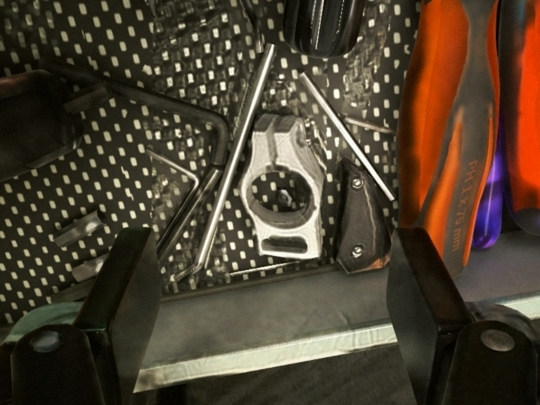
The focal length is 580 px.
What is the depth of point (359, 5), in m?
0.184
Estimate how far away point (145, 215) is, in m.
0.226
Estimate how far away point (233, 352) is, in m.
0.204
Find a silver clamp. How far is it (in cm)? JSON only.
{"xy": [275, 153], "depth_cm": 20.5}
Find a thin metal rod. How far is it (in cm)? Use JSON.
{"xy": [335, 117], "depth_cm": 21.1}
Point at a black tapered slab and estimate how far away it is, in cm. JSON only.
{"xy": [361, 220], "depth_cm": 22.1}
